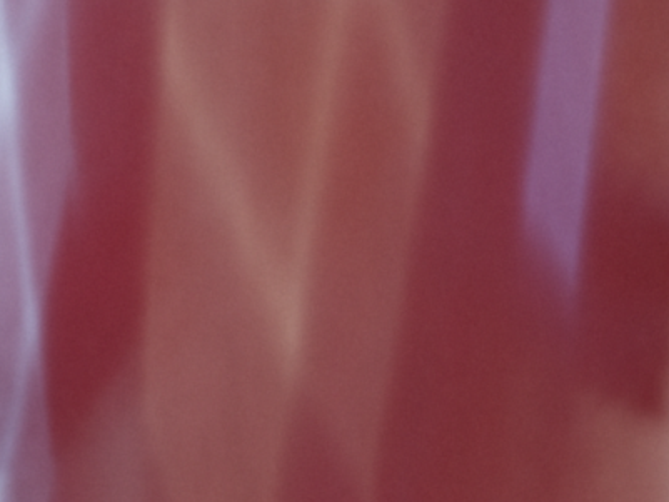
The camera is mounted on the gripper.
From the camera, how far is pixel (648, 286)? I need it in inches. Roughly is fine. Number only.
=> 3
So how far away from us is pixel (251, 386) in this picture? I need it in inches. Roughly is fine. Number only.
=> 3
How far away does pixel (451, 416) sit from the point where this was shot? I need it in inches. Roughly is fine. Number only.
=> 3
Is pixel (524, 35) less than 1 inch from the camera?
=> no
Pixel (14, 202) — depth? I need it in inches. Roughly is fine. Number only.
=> 3
